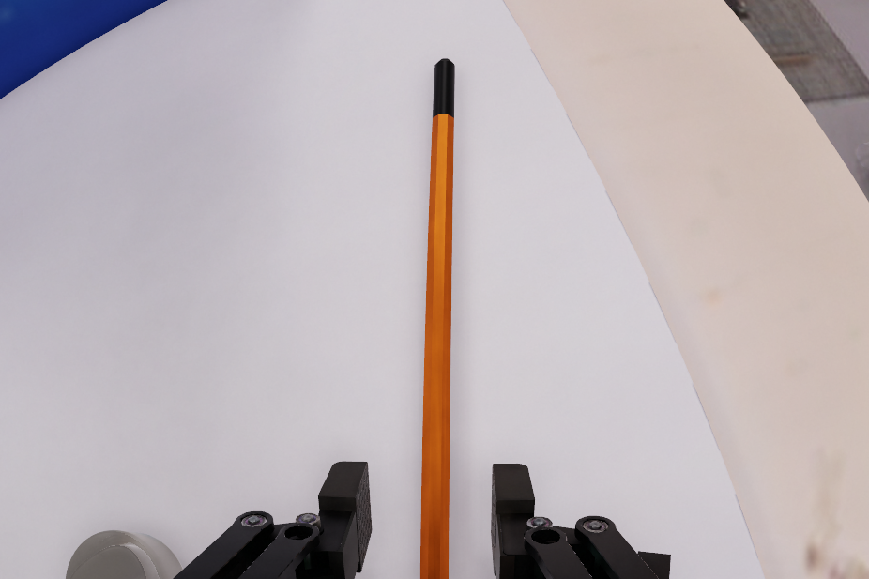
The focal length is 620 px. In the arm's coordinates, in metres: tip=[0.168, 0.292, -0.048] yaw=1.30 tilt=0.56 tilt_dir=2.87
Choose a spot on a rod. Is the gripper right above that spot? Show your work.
Rod: pixel (433, 451)
Going straight down, the gripper lands at: (432, 509)
Error right in the picture ~ 0.000 m
Error up in the picture ~ 0.015 m
Picture right, in the arm's axes = (cos(yaw), sin(yaw)) = (cos(1.30), sin(1.30)) = (0.267, 0.964)
Picture up, in the arm's axes = (-sin(yaw), cos(yaw)) = (-0.964, 0.267)
Move = error right * picture right + error up * picture up = 0.000 * (0.267, 0.964) + 0.015 * (-0.964, 0.267) = (-0.014, 0.004) m
New position = tip + move = (0.168, 0.292) + (-0.014, 0.004) = (0.154, 0.296) m
Distance to move = sqrt((-0.014)**2 + 0.004**2) = 0.015 m
Lined up (within 0.02 m)? 0.015 < 0.02, so yes
